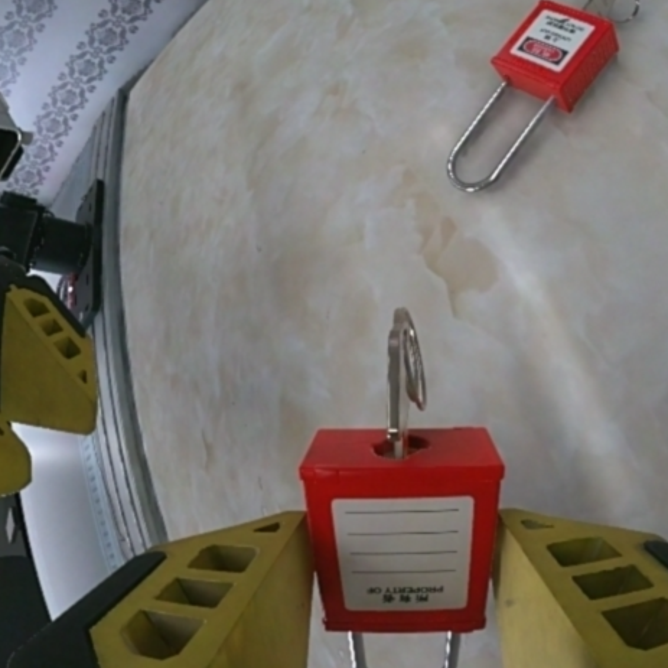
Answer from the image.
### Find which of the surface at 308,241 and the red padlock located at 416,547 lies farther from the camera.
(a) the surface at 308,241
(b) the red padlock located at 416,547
(a) the surface at 308,241

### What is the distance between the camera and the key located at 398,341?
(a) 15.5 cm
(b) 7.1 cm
(b) 7.1 cm

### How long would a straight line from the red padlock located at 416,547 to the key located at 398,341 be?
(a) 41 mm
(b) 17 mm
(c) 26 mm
(a) 41 mm

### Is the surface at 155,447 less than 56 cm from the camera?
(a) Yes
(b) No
(a) Yes

